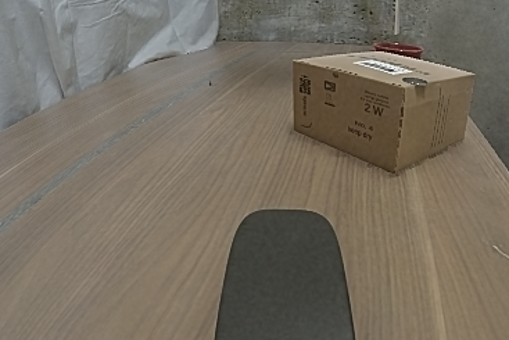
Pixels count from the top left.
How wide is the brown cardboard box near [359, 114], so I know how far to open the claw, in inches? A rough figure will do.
I'd say 8 in.

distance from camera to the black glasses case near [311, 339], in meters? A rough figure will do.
Around 0.15 m.

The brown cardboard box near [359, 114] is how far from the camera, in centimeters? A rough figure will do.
Close to 36 cm.

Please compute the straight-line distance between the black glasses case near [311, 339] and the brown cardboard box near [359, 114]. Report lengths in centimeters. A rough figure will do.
I get 26 cm.

